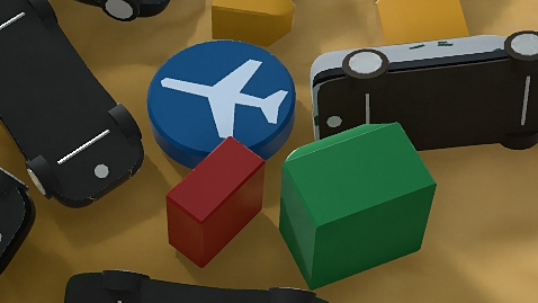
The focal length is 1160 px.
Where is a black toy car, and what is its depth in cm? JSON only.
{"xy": [75, 119], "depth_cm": 30.4}
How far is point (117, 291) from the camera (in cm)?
27.1
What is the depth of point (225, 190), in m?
0.277
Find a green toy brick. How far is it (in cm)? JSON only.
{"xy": [367, 215], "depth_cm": 26.6}
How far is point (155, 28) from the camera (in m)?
0.338
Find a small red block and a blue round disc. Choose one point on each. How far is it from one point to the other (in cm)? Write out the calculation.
Small red block: at (198, 211), depth ~ 27.4 cm
Blue round disc: at (238, 88), depth ~ 31.0 cm
Offset across the image ~ 3.6 cm
Depth offset = 31.0 - 27.4 = 3.6 cm
Straight-line distance = sqrt(offset across the image**2 + depth offset**2) = sqrt(3.6**2 + 3.6**2) = 5.1 cm
